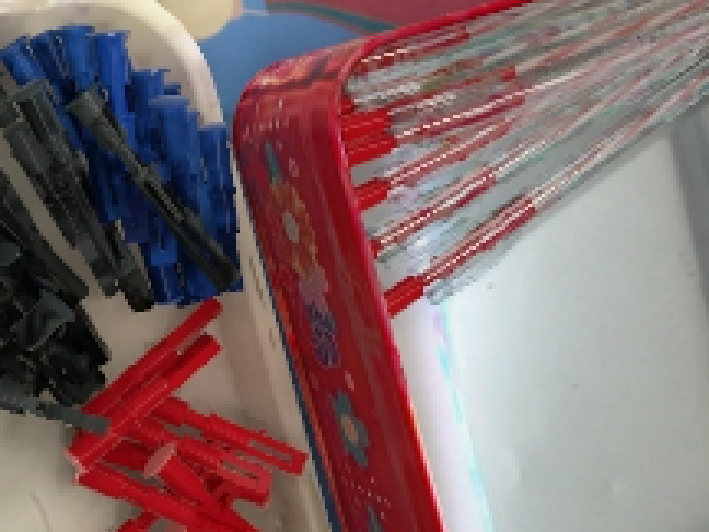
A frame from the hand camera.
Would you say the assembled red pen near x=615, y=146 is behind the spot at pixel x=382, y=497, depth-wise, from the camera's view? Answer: Yes
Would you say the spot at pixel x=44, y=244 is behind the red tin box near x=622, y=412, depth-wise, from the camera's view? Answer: No
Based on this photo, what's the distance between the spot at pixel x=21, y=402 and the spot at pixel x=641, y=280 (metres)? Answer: Approximately 0.197 m
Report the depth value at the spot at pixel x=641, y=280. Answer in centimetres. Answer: Approximately 35.7 cm
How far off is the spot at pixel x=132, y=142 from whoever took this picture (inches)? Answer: Approximately 10.3 in
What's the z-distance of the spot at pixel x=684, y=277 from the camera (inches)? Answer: Approximately 14.3 in
